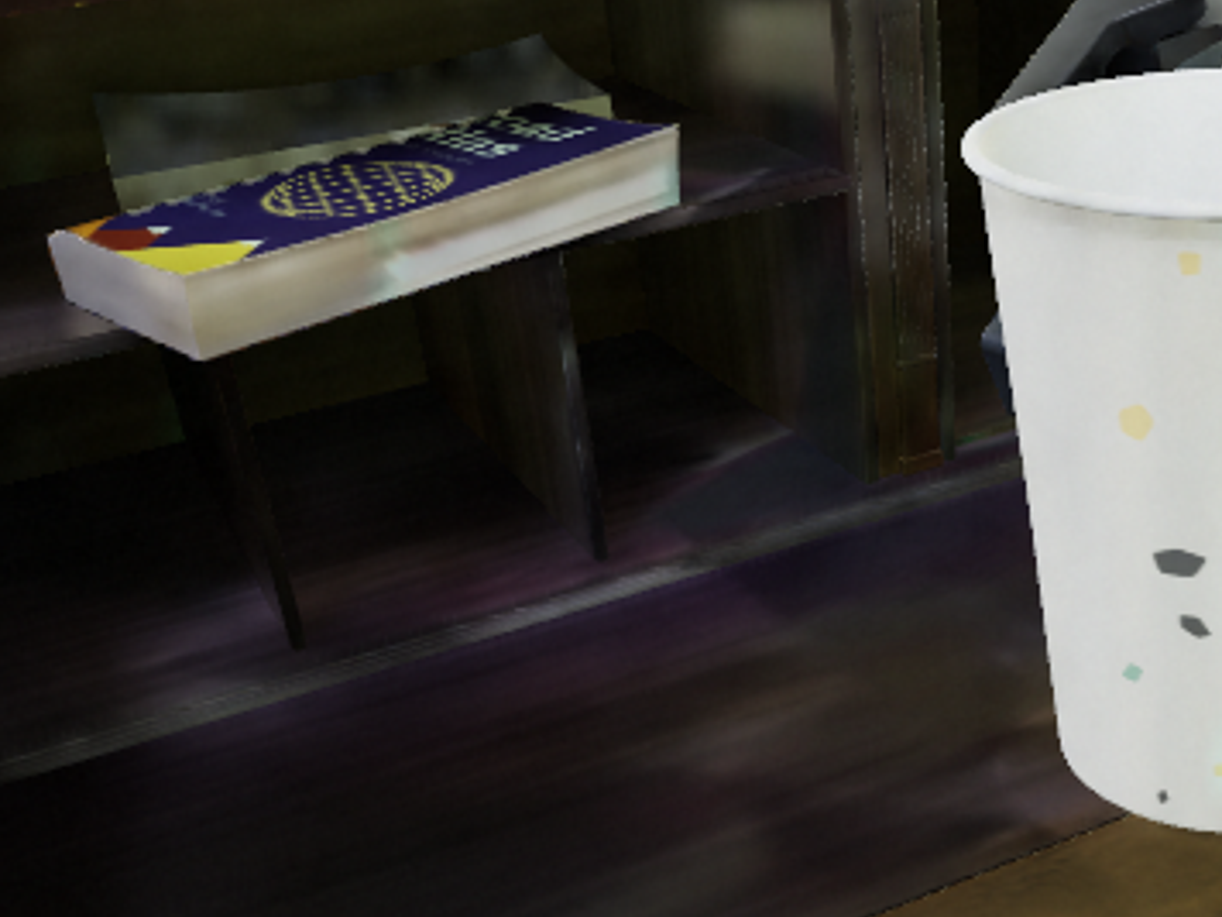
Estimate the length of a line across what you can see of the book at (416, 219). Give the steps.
Real span ≈ 20.7 cm
Opposite edges: (83, 309), (676, 149)
Span in the image = √((676 - 83)² + (309 - 149)²) = 614 px
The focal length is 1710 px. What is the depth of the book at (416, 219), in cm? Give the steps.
Depth = focal length · real span / span in the image = 1710 · 20.7 / 614 = 57.6 cm
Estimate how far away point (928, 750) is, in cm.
55.0
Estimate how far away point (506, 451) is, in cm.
75.5
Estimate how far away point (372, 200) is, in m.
0.563
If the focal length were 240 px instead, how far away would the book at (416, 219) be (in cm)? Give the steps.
Depth = focal length · real span / span in the image = 240 · 20.7 / 614 = 8.1 cm
